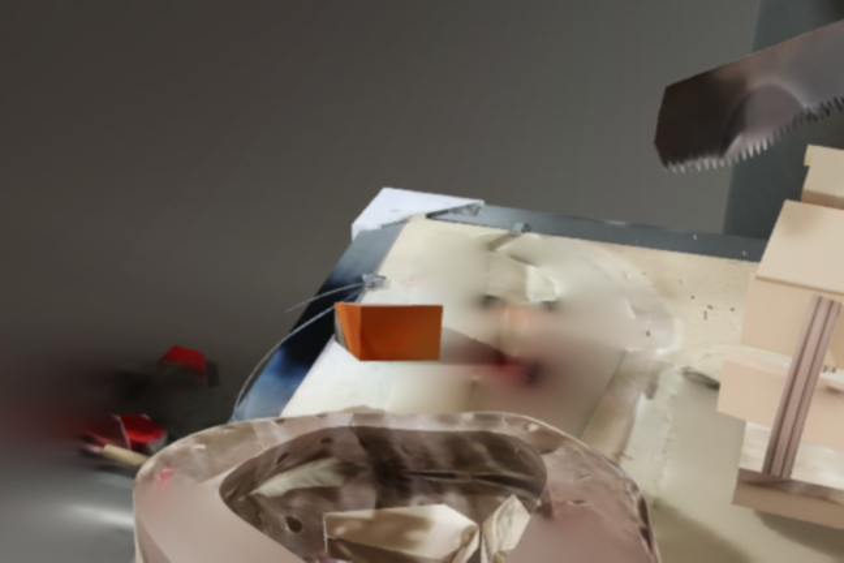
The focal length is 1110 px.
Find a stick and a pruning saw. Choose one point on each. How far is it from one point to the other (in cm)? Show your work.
Stick: pixel (117, 452), depth ≈ 161.2 cm
Pruning saw: pixel (769, 101), depth ≈ 66.1 cm
Gap across the image ≈ 67.9 cm
Depth gap = 161.2 - 66.1 = 95.1 cm
Total distance = √(gap across the image² + depth gap²) = √(67.9² + 95.1²) = 116.9 cm
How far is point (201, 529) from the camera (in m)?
0.621
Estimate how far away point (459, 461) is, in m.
0.722
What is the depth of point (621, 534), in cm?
60.0
